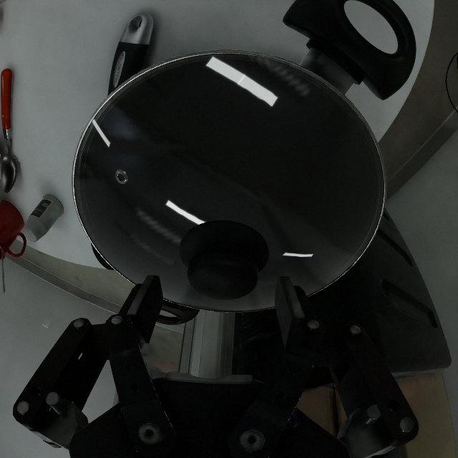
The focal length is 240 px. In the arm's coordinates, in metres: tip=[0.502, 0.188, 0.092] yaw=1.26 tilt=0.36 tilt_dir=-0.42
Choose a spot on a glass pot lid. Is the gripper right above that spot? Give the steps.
Glass pot lid: at (286, 178)
Going straight down, the gripper lands at: (220, 251)
Gap right in the picture ~ 0.037 m
Gap up in the picture ~ 0.057 m
Picture right, in the arm's axes = (cos(yaw), sin(yaw)) = (cos(1.26), sin(1.26)) = (0.306, 0.952)
Picture up, in the arm's axes = (-sin(yaw), cos(yaw)) = (-0.952, 0.306)
Move = gap right * picture right + gap up * picture up = 0.037 * (0.306, 0.952) + 0.057 * (-0.952, 0.306) = (-0.043, 0.053) m
New position = tip + move = (0.502, 0.188) + (-0.043, 0.053) = (0.459, 0.241) m
Distance to move = sqrt((-0.043)**2 + 0.053**2) = 0.068 m
Lined up (within 0.02 m)? 0.068 >= 0.02, so no
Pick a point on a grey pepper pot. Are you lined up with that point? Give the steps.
Grey pepper pot: at (43, 213)
Going straight down, the gripper lands at: (220, 251)
Gap right in the picture ~ -0.267 m
Gap up in the picture ~ -0.042 m, ignoring height (the point only appears above the landing spot because of the viewpoint)
Picture right, in the arm's axes = (cos(yaw), sin(yaw)) = (cos(1.26), sin(1.26)) = (0.306, 0.952)
Picture up, in the arm's axes = (-sin(yaw), cos(yaw)) = (-0.952, 0.306)
Move = gap right * picture right + gap up * picture up = -0.267 * (0.306, 0.952) + (-0.042) * (-0.952, 0.306) = (-0.042, -0.267) m
New position = tip + move = (0.502, 0.188) + (-0.042, -0.267) = (0.460, -0.079) m
Distance to move = sqrt((-0.042)**2 + (-0.267)**2) = 0.270 m
Lined up (within 0.02 m)? 0.270 >= 0.02, so no
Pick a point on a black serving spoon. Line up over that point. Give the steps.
Black serving spoon: at (134, 44)
Going straight down, the gripper lands at: (220, 251)
Gap right in the picture ~ -0.080 m
Gap up in the picture ~ 0.138 m
Picture right, in the arm's axes = (cos(yaw), sin(yaw)) = (cos(1.26), sin(1.26)) = (0.306, 0.952)
Picture up, in the arm's axes = (-sin(yaw), cos(yaw)) = (-0.952, 0.306)
Move = gap right * picture right + gap up * picture up = -0.080 * (0.306, 0.952) + 0.138 * (-0.952, 0.306) = (-0.156, -0.034) m
New position = tip + move = (0.502, 0.188) + (-0.156, -0.034) = (0.346, 0.154) m
Distance to move = sqrt((-0.156)**2 + (-0.034)**2) = 0.160 m
Lined up before the move (within 0.02 m)? 0.160 >= 0.02, so no
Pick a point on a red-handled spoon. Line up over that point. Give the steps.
Red-handled spoon: at (7, 164)
Going straight down, the gripper lands at: (220, 251)
Gap right in the picture ~ -0.348 m
Gap up in the picture ~ 0.033 m
Picture right, in the arm's axes = (cos(yaw), sin(yaw)) = (cos(1.26), sin(1.26)) = (0.306, 0.952)
Picture up, in the arm's axes = (-sin(yaw), cos(yaw)) = (-0.952, 0.306)
Move = gap right * picture right + gap up * picture up = -0.348 * (0.306, 0.952) + 0.033 * (-0.952, 0.306) = (-0.138, -0.321) m
New position = tip + move = (0.502, 0.188) + (-0.138, -0.321) = (0.364, -0.133) m
Distance to move = sqrt((-0.138)**2 + (-0.321)**2) = 0.349 m
Lined up before the move (within 0.02 m)? 0.349 >= 0.02, so no
